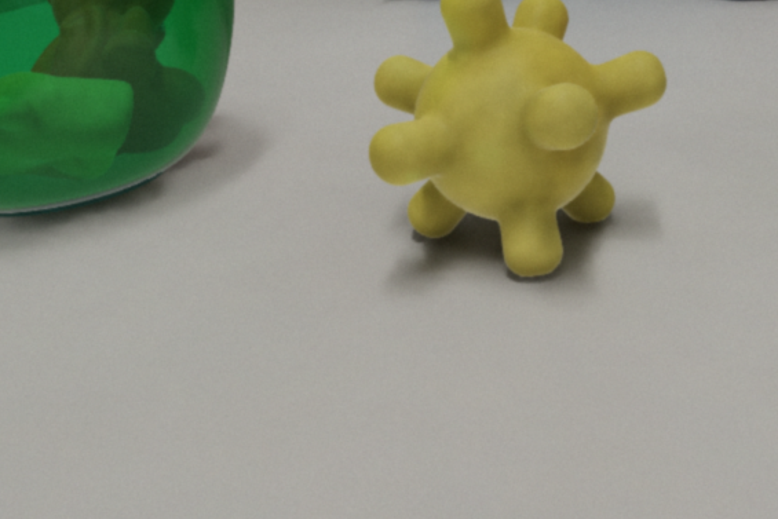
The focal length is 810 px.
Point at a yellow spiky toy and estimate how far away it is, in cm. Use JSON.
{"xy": [490, 113], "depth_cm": 18.5}
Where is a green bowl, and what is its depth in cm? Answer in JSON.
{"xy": [6, 40], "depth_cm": 21.7}
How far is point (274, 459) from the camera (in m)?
0.144
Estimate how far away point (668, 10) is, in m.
0.521
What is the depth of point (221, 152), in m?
0.320
